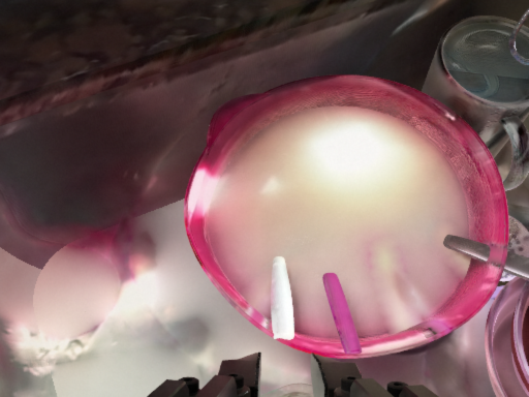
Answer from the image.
jaws-to-white utensil located at (278, 309) translation (inches; count right and up and forward as positive): (-0.1, 0.0, 3.8)
gripper move toward the pink basin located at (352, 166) (inches; positive means right and up and forward): (1.9, 3.3, 6.2)
L/R offset from the jaws to the purple utensil located at (343, 328) (inches; count right as positive): 1.4
